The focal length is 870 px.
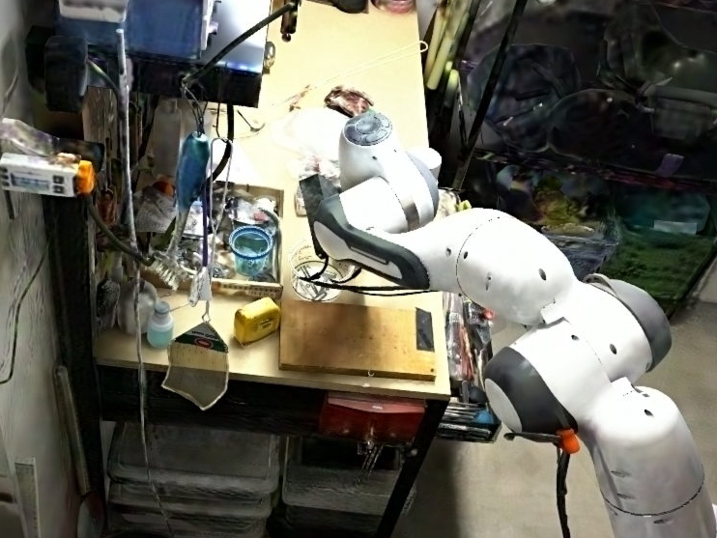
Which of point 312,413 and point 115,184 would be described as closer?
point 115,184

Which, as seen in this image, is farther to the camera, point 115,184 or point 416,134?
point 416,134

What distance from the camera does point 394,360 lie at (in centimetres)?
146.3

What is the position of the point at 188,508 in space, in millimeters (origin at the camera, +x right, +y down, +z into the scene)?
(-340, 480, 1749)

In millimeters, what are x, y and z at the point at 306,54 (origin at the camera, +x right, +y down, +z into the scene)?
(-122, -507, 2066)

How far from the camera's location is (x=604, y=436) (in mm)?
900

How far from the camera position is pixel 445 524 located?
2.314 meters

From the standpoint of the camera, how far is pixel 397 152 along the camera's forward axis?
1.223 meters

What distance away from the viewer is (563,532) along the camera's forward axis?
2.989ft

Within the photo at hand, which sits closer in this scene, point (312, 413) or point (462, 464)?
point (312, 413)

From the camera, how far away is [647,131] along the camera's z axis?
7.816ft

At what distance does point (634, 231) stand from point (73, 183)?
6.862 ft

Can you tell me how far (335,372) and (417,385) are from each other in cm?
14.0

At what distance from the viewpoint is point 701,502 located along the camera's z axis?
3.012 feet

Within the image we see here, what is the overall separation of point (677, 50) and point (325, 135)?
1.152m

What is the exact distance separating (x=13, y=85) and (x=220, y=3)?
0.900 ft

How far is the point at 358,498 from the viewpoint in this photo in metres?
1.815

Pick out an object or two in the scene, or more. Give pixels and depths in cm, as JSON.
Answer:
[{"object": "hanging flat sheet", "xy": [191, 380], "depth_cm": 137.8}, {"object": "wooden board", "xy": [309, 332], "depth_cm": 147.3}, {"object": "yellow tape measure", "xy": [251, 326], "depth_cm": 141.9}, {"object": "blue cup", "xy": [255, 251], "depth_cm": 157.7}, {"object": "dish brush", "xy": [192, 157], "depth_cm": 105.0}]
